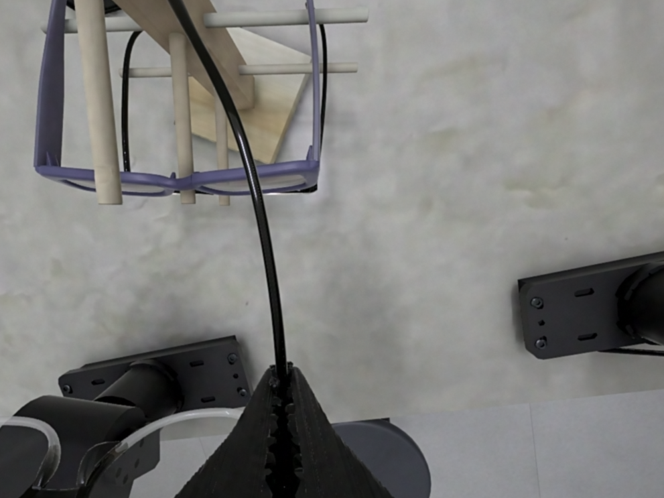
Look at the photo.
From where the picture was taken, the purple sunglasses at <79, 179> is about 6 in away.
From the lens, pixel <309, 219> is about 12 in away.
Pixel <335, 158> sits 12 in from the camera.
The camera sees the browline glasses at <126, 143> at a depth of 9 in.
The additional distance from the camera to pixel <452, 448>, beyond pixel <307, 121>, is 34 in.
